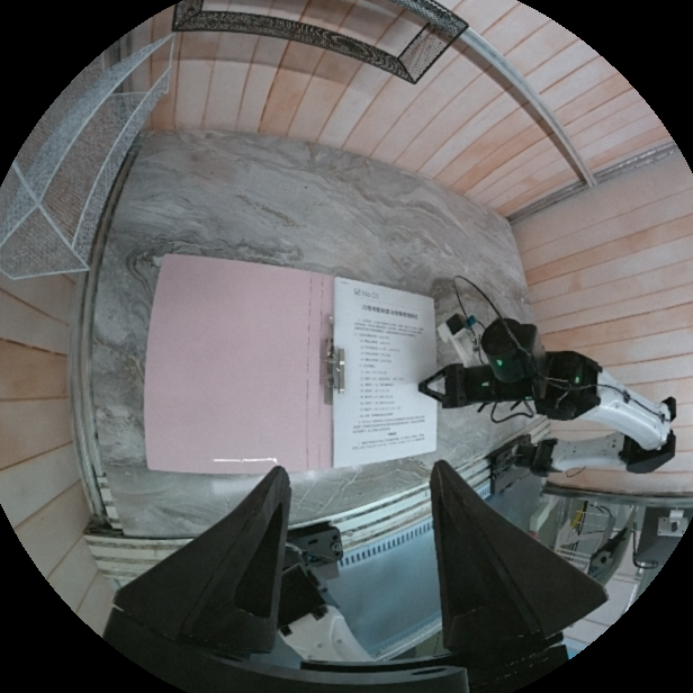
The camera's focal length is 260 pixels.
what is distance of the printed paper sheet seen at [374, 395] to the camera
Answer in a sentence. Its depth is about 16.3 inches.
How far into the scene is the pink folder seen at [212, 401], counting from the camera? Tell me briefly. Looks like 12.4 inches.
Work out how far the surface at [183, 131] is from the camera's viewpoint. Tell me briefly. Close to 12.7 inches.
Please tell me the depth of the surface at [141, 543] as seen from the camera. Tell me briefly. Depth: 8.9 inches.
